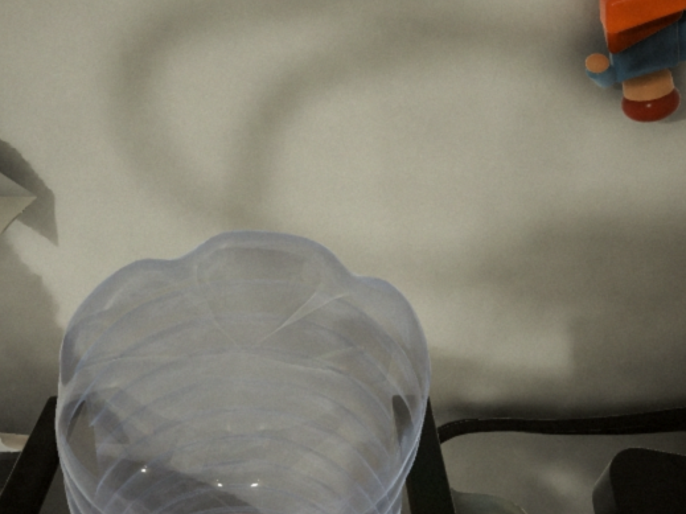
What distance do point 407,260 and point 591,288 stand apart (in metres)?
0.050

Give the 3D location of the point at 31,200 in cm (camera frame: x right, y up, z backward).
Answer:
(-7.8, 1.4, -23.3)

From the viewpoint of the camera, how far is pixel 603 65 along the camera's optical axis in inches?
7.47

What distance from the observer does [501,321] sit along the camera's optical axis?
266mm

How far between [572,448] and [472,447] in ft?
0.106

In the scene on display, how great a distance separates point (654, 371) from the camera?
27.9 cm

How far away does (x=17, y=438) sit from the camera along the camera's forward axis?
291 millimetres

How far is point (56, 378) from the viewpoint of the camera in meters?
0.294

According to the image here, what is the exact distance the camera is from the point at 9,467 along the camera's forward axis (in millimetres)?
313

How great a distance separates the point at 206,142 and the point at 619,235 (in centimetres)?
10.7

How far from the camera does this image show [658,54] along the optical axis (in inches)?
7.64

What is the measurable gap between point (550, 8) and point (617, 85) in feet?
0.084

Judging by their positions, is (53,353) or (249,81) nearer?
(249,81)

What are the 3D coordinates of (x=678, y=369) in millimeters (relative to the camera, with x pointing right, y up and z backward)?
(98, -33, -277)

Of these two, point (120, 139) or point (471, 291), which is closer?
point (120, 139)

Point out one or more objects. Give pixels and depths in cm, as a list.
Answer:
- small toy figurine (653, 12): 17.9 cm

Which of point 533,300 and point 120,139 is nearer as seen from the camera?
point 120,139

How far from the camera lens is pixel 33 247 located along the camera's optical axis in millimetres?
253
